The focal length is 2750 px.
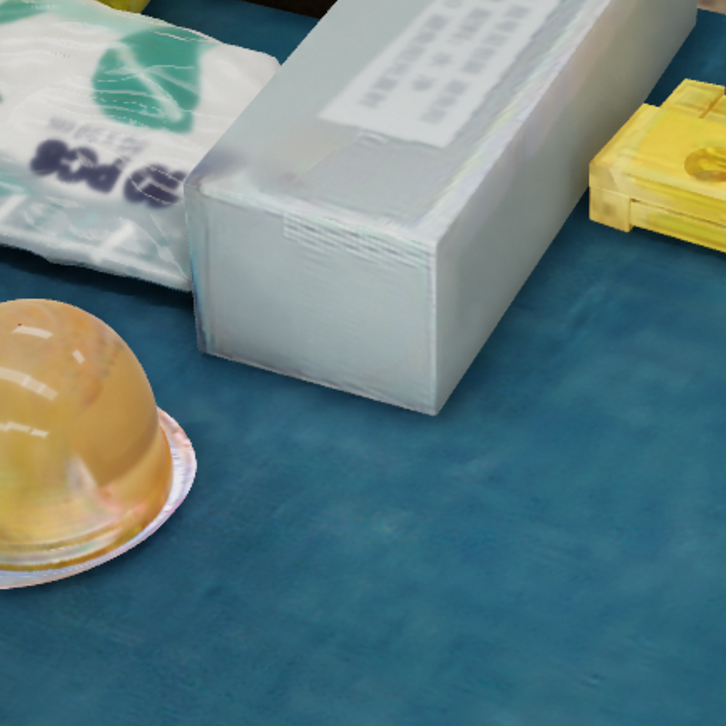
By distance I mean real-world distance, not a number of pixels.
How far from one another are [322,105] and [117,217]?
0.078 m

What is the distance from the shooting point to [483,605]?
0.760 m

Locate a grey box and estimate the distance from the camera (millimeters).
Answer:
(399, 171), 815 millimeters

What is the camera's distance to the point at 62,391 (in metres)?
0.759

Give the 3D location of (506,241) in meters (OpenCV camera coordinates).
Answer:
(0.044, -0.037, 0.845)

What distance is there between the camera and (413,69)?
85.9cm

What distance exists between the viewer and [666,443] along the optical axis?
811mm

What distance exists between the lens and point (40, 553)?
77.1 centimetres

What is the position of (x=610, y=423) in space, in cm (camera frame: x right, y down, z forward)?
(7.4, 1.8, 81.9)

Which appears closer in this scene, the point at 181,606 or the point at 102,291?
the point at 181,606

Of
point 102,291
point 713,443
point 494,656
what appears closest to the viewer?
point 494,656

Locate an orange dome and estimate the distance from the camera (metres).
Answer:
(10, 428), 0.756 metres

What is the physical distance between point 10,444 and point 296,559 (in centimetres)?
8.7

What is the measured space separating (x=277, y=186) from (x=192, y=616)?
0.440ft

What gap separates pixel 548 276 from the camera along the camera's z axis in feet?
2.877

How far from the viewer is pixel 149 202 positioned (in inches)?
34.40

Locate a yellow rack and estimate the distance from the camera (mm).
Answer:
(715,161), 893 mm

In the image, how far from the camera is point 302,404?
83.1cm

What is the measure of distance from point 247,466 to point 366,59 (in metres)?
0.142

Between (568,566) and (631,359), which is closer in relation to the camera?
(568,566)
